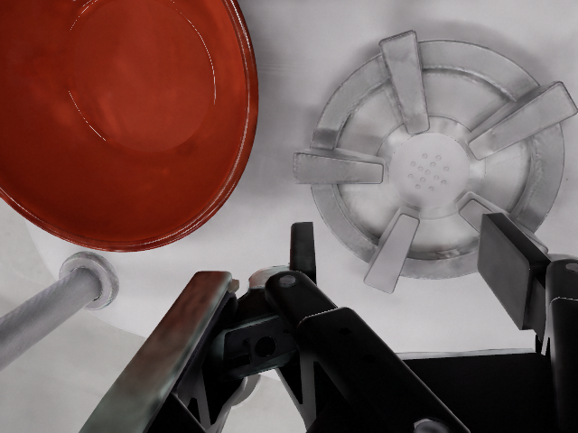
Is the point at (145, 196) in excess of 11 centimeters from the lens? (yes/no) Yes.
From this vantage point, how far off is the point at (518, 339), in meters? 0.295
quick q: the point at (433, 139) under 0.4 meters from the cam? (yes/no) Yes.
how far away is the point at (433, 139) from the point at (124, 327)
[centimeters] 25.6
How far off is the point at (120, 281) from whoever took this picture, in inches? 13.7
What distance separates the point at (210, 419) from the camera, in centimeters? 11.2
